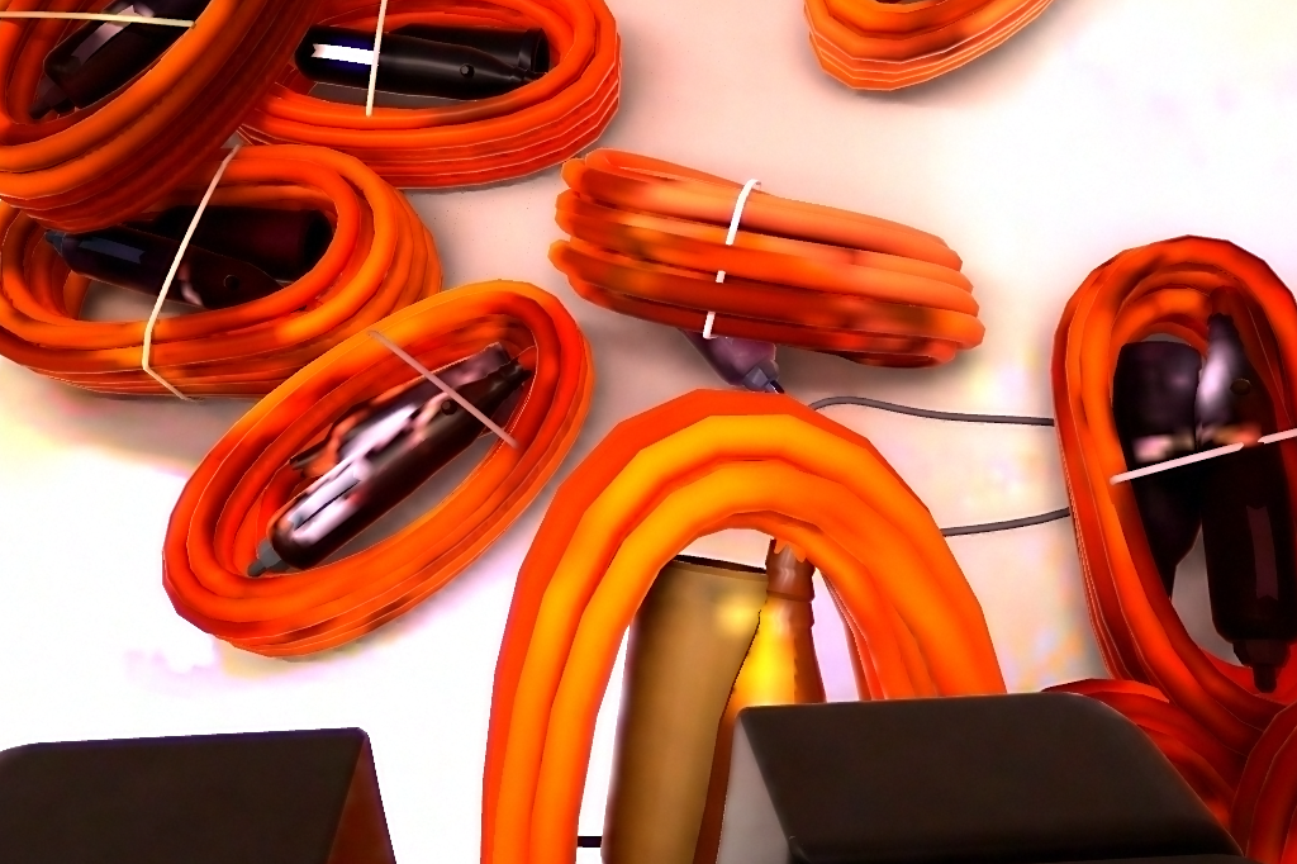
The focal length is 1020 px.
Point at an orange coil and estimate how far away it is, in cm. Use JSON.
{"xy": [580, 606], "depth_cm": 15.4}
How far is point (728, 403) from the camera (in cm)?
16.2
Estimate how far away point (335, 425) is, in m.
0.310
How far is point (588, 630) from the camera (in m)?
0.150
